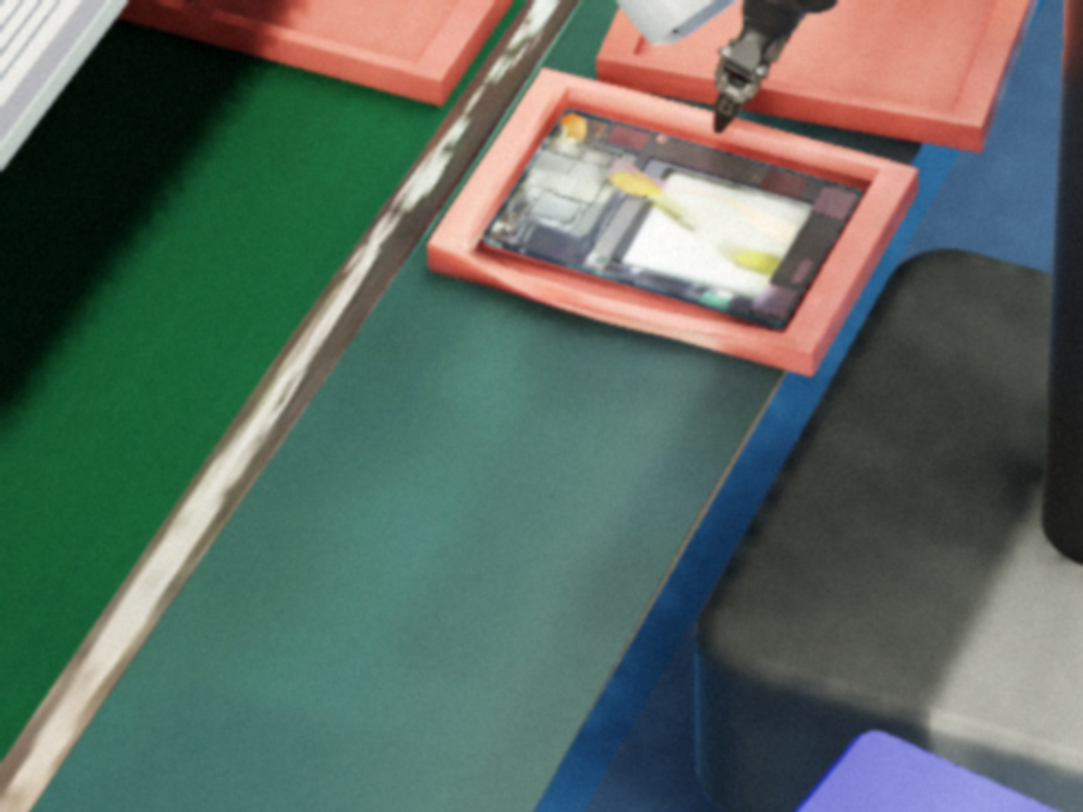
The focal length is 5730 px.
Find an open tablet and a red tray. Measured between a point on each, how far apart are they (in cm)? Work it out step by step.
Open tablet: pixel (702, 244), depth ≈ 452.3 cm
Red tray: pixel (789, 342), depth ≈ 443.3 cm
Offset across the image ≈ 10.6 cm
Depth offset = 452.3 − 443.3 = 9.0 cm
Distance = √(offset across the image² + depth offset²) = √(10.6² + 9.0²) = 13.9 cm
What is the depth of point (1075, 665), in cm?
487.7
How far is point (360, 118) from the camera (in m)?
4.665
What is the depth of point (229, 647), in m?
4.241
